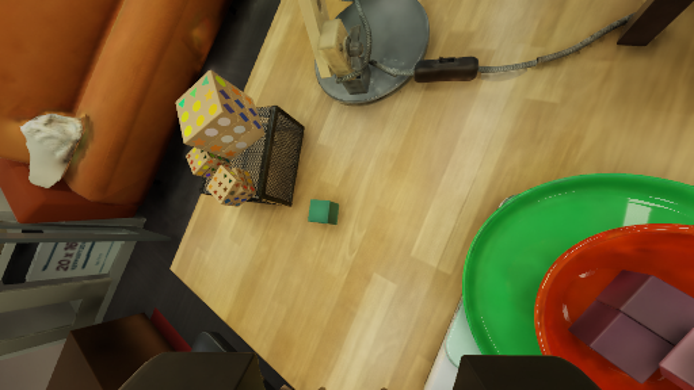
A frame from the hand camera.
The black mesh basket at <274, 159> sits 273 mm from the camera.
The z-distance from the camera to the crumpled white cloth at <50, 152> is 1235 mm.
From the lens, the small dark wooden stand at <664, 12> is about 166 mm away.
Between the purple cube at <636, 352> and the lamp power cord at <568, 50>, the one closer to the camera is the purple cube.
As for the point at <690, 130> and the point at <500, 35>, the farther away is the point at <500, 35>.
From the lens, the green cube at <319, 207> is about 263 mm away.
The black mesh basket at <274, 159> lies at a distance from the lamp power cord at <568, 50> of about 301 mm.
